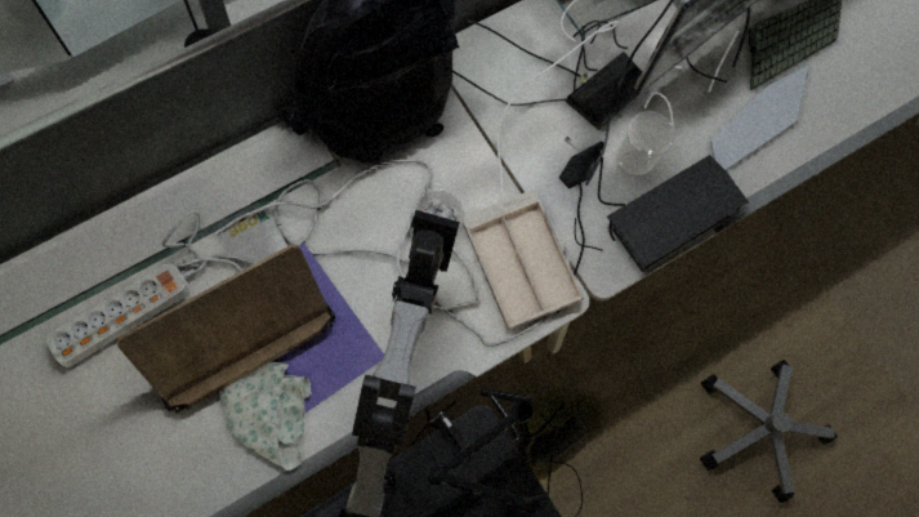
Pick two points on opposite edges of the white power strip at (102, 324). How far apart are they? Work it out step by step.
Real size ≈ 34.0 cm
Edge pixels: (53, 354), (193, 269)
Size in pixels = √((193 − 53)² + (354 − 269)²) = 164 px
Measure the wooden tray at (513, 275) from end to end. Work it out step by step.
Real size ≈ 28.0 cm
Edge pixels: (498, 203), (546, 315)
Size in pixels = √((546 − 498)² + (315 − 203)²) = 122 px
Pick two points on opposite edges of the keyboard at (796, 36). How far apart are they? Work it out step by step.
Real size ≈ 13.6 cm
Edge pixels: (782, 11), (808, 56)
Size in pixels = √((808 − 782)² + (56 − 11)²) = 52 px
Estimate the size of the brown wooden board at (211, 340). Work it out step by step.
Real size ≈ 39.5 cm
Edge pixels: (144, 377), (316, 284)
Size in pixels = √((316 − 144)² + (377 − 284)²) = 196 px
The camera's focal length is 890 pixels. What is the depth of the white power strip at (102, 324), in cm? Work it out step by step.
Depth = focal length × real size / size in pixels = 890 × 34.0 / 164 = 184.5 cm
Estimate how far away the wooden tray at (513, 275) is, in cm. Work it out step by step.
Depth = focal length × real size / size in pixels = 890 × 28.0 / 122 = 204.3 cm
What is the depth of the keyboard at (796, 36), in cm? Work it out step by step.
Depth = focal length × real size / size in pixels = 890 × 13.6 / 52 = 232.8 cm
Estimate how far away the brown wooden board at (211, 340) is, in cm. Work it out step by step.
Depth = focal length × real size / size in pixels = 890 × 39.5 / 196 = 179.4 cm
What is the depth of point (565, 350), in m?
2.734
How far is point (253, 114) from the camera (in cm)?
205.1
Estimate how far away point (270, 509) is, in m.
2.550
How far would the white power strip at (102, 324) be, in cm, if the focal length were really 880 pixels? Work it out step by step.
Depth = focal length × real size / size in pixels = 880 × 34.0 / 164 = 182.4 cm
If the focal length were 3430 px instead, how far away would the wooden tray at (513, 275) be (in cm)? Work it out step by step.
Depth = focal length × real size / size in pixels = 3430 × 28.0 / 122 = 787.2 cm
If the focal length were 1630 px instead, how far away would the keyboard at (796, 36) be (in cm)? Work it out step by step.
Depth = focal length × real size / size in pixels = 1630 × 13.6 / 52 = 426.3 cm
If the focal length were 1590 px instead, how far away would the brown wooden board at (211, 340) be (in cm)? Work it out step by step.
Depth = focal length × real size / size in pixels = 1590 × 39.5 / 196 = 320.4 cm
